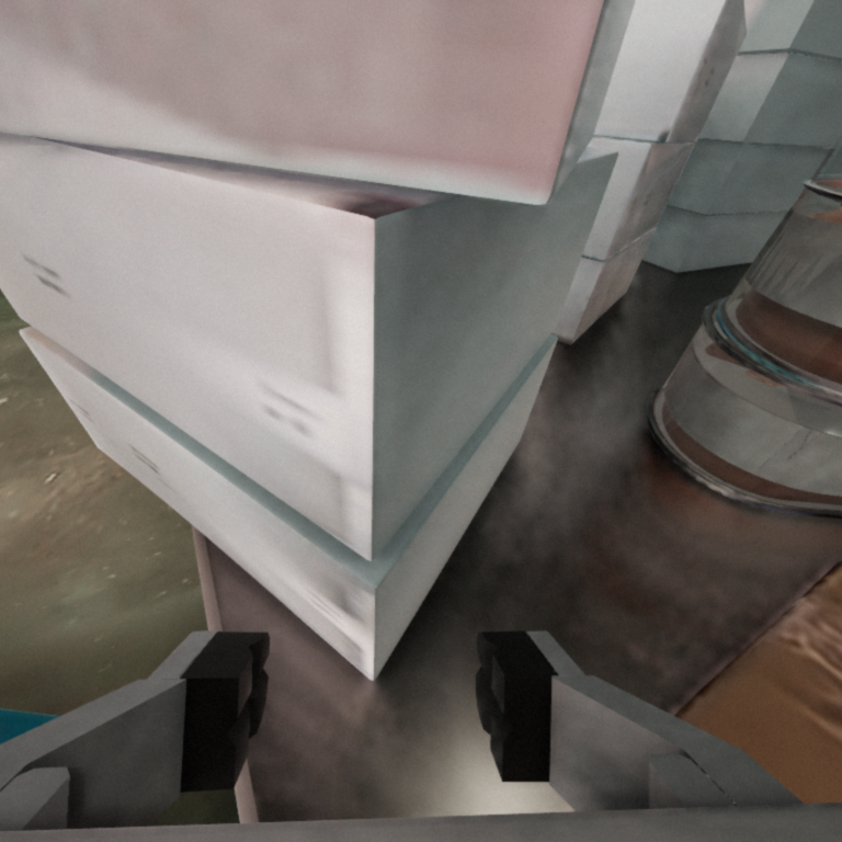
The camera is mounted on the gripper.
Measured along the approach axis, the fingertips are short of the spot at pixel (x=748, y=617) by 51 millimeters.
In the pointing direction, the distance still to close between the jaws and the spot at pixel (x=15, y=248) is 23 millimeters.
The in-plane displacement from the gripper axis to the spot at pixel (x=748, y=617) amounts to 141 millimeters right and 21 millimeters down.
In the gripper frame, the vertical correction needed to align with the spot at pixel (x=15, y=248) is 100 millimeters up.
